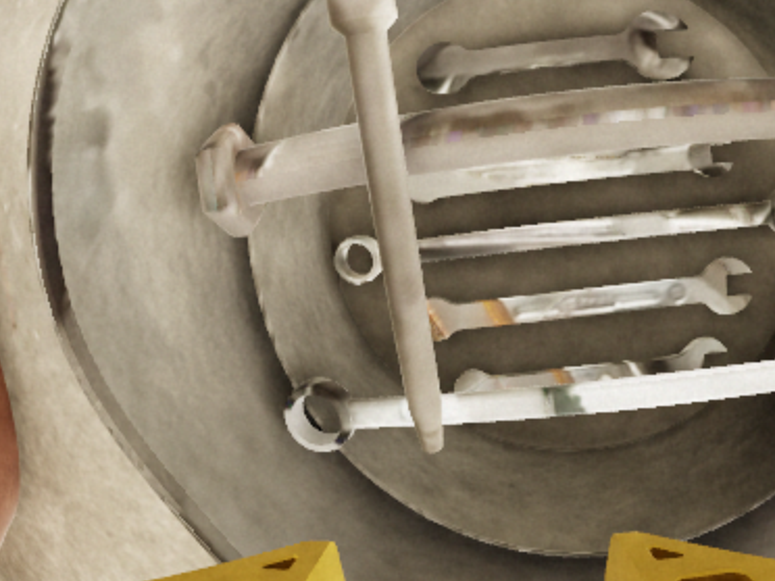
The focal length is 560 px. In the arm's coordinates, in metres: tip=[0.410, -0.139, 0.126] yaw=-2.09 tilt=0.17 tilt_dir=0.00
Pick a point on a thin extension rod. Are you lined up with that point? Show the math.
Thin extension rod: pixel (369, 3)
Where the gripper would land: (504, 315)
Error right in the picture ≈ -0.031 m
Error up in the picture ≈ 0.117 m
Picture right, in the arm's axes = (cos(yaw), sin(yaw)) = (cos(-2.09), sin(-2.09)) = (-0.496, -0.868)
Picture up, in the arm's axes = (-sin(yaw), cos(yaw)) = (0.868, -0.496)
Move = error right · picture right + error up · picture up = -0.031 · (-0.496, -0.868) + 0.117 · (0.868, -0.496) = (0.117, -0.031) m
New position = tip + move = (0.410, -0.139) + (0.117, -0.031) = (0.527, -0.170) m
Distance to move = √(0.117² + (-0.031)²) = 0.121 m
Lined up (within 0.02 m)? 0.121 ≥ 0.02, so no
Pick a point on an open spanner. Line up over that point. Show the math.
Open spanner: pixel (448, 317)
Where the gripper would land: (504, 315)
Error right in the picture ≈ -0.026 m
Error up in the picture ≈ 0.000 m
Picture right, in the arm's axes = (cos(yaw), sin(yaw)) = (cos(-2.09), sin(-2.09)) = (-0.496, -0.868)
Picture up, in the arm's axes = (-sin(yaw), cos(yaw)) = (0.868, -0.496)
Move = error right · picture right + error up · picture up = -0.026 · (-0.496, -0.868) + 0.000 · (0.868, -0.496) = (0.013, 0.023) m
New position = tip + move = (0.410, -0.139) + (0.013, 0.023) = (0.423, -0.116) m
Distance to move = √(0.013² + 0.023²) = 0.026 m
Lined up before moving (within 0.02 m)? 0.026 ≥ 0.02, so no
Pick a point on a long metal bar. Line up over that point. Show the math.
Long metal bar: pixel (567, 136)
Where the gripper would land: (504, 315)
Error right in the picture ≈ 0.024 m
Error up in the picture ≈ 0.077 m
Picture right, in the arm's axes = (cos(yaw), sin(yaw)) = (cos(-2.09), sin(-2.09)) = (-0.496, -0.868)
Picture up, in the arm's axes = (-sin(yaw), cos(yaw)) = (0.868, -0.496)
Move = error right · picture right + error up · picture up = 0.024 · (-0.496, -0.868) + 0.077 · (0.868, -0.496) = (0.055, -0.059) m
New position = tip + move = (0.410, -0.139) + (0.055, -0.059) = (0.465, -0.198) m
Distance to move = √(0.055² + (-0.059)²) = 0.081 m
Lined up before moving (within 0.02 m)? 0.081 ≥ 0.02, so no
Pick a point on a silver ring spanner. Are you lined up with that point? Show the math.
Silver ring spanner: pixel (519, 240)
Where the gripper would land: (504, 315)
Error right in the picture ≈ 0.008 m
Error up in the picture ≈ 0.036 m
Picture right, in the arm's axes = (cos(yaw), sin(yaw)) = (cos(-2.09), sin(-2.09)) = (-0.496, -0.868)
Picture up, in the arm's axes = (-sin(yaw), cos(yaw)) = (0.868, -0.496)
Move = error right · picture right + error up · picture up = 0.008 · (-0.496, -0.868) + 0.036 · (0.868, -0.496) = (0.027, -0.025) m
New position = tip + move = (0.410, -0.139) + (0.027, -0.025) = (0.437, -0.164) m
Distance to move = √(0.027² + (-0.025)²) = 0.037 m
Lined up (within 0.02 m)? 0.037 ≥ 0.02, so no
